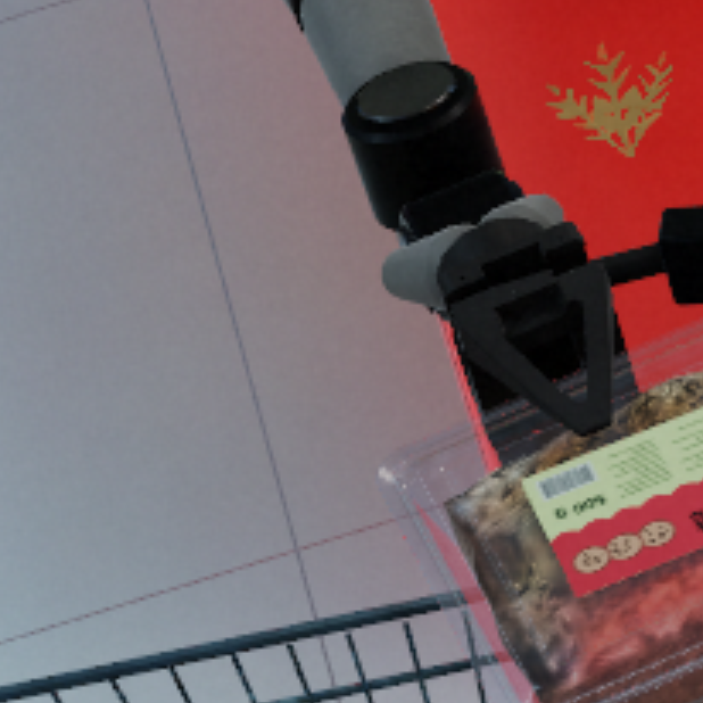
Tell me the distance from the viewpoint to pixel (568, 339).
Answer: I'd say 2.25 m.
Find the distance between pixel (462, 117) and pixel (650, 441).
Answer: ~0.25 m
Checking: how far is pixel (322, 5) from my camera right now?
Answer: I'd say 2.46 m.
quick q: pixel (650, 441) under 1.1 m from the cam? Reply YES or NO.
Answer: NO.
